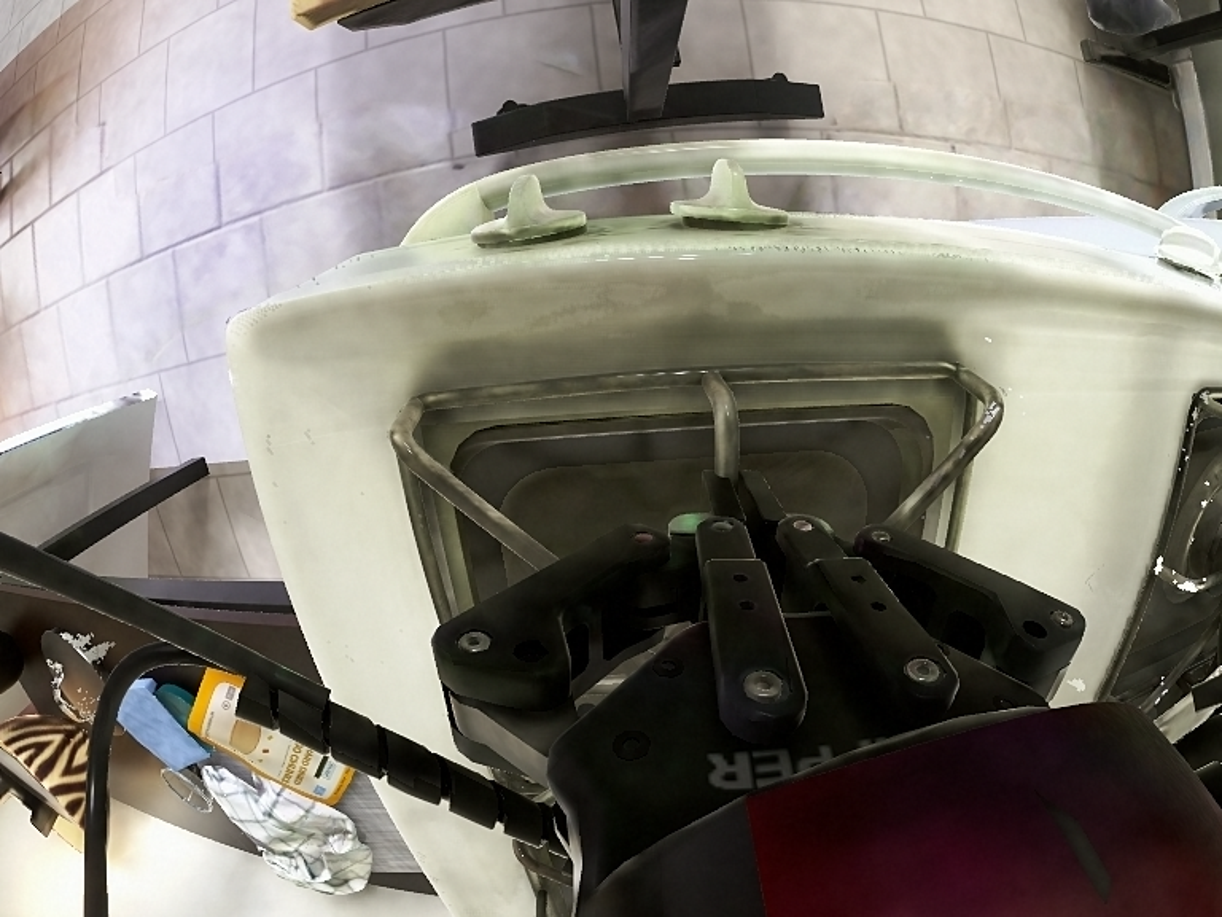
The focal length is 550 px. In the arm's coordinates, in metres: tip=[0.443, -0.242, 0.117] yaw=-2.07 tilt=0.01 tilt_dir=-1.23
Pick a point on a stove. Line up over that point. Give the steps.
Stove: pixel (643, 159)
Going straight down, the gripper lands at: (705, 451)
Gap right in the image ≈ -0.024 m
Gap up in the image ≈ 0.135 m
Image right, in the arm's axes = (cos(yaw), sin(yaw)) = (cos(-2.07), sin(-2.07)) = (-0.479, -0.878)
Image up, in the arm's axes = (-sin(yaw), cos(yaw)) = (0.878, -0.479)
Move = gap right × image right + gap up × image up = -0.024 × (-0.479, -0.878) + 0.135 × (0.878, -0.479) = (0.130, -0.044) m
Goal = tip + move = (0.443, -0.242) + (0.130, -0.044) = (0.573, -0.286) m
Length of the move = √(0.130² + (-0.044)²) = 0.137 m
Lined up to begin with (within 0.02 m)? 0.137 ≥ 0.02, so no
